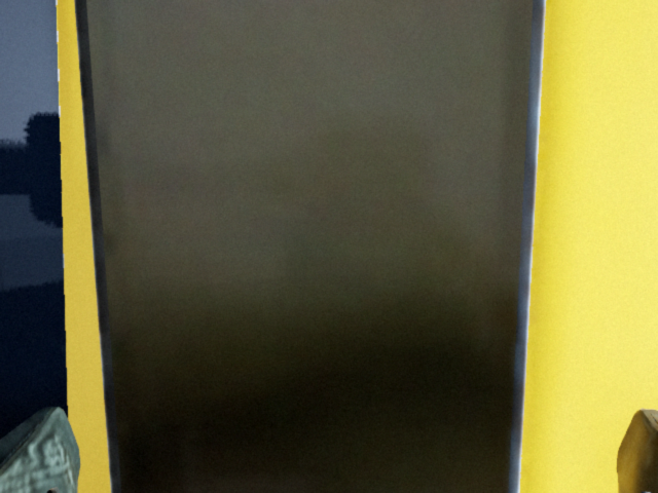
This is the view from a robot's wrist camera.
| distance from camera to pixel x=350, y=292 (cm) | 10.3 |
| pixel x=229, y=443 distance from lens (cm) | 10.8 |
| pixel x=441, y=30 z-depth (cm) | 9.5 |
| pixel x=330, y=357 depth estimate (cm) | 10.5 |
| pixel x=60, y=196 distance to camera (cm) | 10.2 |
| camera range to pixel x=56, y=332 (cm) | 10.6 |
